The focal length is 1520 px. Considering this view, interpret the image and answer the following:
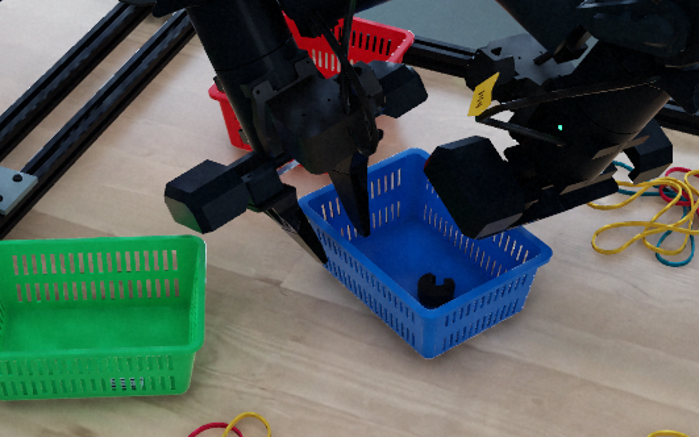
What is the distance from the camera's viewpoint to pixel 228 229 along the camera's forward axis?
45.34 inches

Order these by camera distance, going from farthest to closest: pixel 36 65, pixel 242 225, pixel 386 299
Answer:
pixel 36 65, pixel 242 225, pixel 386 299

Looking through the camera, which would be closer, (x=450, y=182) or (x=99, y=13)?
(x=450, y=182)

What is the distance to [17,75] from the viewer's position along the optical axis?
1308 mm

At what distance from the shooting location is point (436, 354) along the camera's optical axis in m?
1.040

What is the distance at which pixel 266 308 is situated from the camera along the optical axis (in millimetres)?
1085

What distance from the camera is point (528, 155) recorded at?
0.996 meters

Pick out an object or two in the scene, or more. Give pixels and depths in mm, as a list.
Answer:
- green basket (165, 357): 979 mm
- yellow rubber band (619, 224): 1150 mm

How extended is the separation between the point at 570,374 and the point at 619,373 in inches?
1.32

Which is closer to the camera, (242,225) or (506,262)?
(506,262)

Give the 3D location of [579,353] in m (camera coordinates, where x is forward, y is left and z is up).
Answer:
(1.052, -0.159, -0.093)

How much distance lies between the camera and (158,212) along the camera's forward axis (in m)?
1.167

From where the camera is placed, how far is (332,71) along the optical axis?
1304 mm

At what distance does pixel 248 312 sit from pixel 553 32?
1.005 ft

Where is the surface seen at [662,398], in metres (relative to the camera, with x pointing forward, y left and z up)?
(1.020, -0.210, -0.120)

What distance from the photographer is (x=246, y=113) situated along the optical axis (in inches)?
39.30

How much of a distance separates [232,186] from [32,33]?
45.5cm

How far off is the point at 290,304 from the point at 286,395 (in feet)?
0.294
